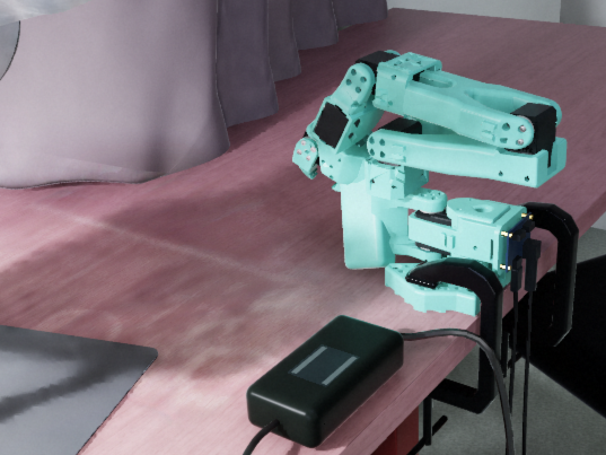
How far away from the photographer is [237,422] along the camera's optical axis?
650 millimetres

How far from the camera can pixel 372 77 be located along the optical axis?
2.477ft

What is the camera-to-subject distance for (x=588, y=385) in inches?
46.19

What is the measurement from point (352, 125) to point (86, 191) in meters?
0.37

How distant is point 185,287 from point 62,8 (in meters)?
0.54

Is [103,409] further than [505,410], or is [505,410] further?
[505,410]

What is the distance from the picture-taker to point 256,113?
3.946 feet

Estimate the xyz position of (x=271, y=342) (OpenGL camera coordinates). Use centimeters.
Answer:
(-2.4, -8.7, -73.9)

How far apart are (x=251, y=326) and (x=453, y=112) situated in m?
0.23

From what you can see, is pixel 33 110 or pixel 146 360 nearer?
pixel 146 360

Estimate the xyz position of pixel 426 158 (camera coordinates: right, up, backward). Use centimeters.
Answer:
(9.3, 5.2, -74.0)

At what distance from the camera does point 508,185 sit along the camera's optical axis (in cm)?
98.6

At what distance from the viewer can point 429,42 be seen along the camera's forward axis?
149.3cm

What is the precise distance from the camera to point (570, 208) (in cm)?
93.0

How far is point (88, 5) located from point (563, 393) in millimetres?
1299

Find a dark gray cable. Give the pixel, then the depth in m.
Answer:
(505, 399), 0.738 m

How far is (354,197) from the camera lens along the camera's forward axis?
0.82 metres

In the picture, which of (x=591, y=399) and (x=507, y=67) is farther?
(x=507, y=67)
